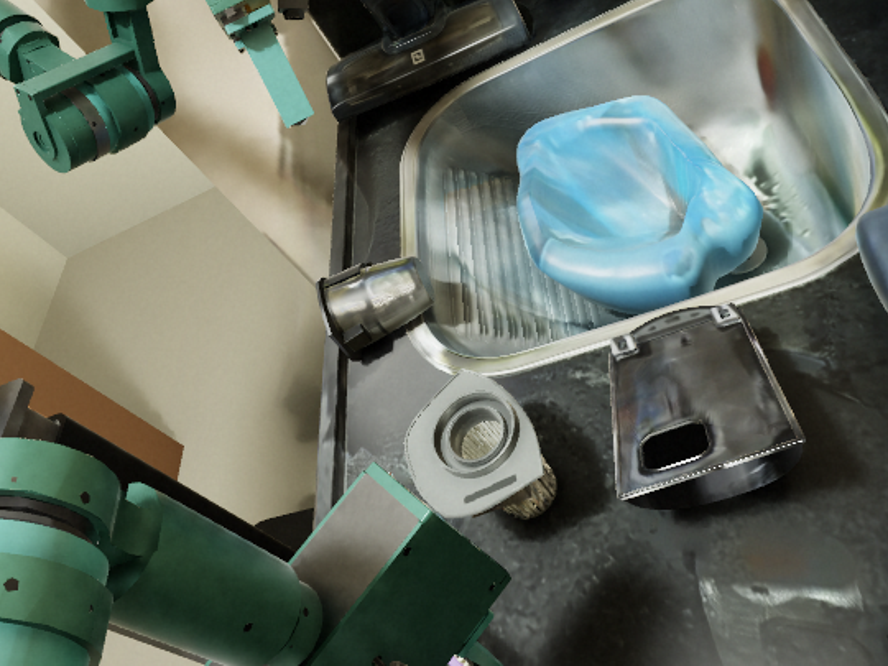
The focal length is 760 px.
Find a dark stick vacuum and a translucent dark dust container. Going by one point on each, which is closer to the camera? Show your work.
Dark stick vacuum: pixel (456, 46), depth ≈ 91.4 cm
Translucent dark dust container: pixel (716, 382), depth ≈ 46.5 cm
Compare the depths: 46.5 < 91.4
Closer: translucent dark dust container
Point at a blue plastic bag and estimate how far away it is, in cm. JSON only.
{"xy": [632, 231], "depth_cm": 81.6}
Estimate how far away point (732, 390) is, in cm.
45.2
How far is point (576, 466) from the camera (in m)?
0.564
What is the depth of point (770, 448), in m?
0.403
